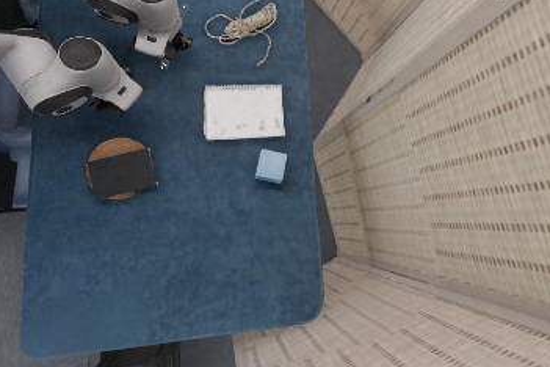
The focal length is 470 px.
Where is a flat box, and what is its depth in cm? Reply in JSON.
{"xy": [133, 178], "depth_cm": 118.5}
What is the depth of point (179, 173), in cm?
124.0
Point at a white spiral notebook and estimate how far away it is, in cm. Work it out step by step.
Location: (251, 119)
Endpoints: (204, 112), (282, 112)
Apparent size = 282 - 204 = 78 px
Actual size ≈ 21.1 cm
Depth = focal length * actual size / apparent size = 470 * 21.1 / 78 = 127.1 cm
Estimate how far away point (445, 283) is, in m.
1.060
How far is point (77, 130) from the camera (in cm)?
120.2
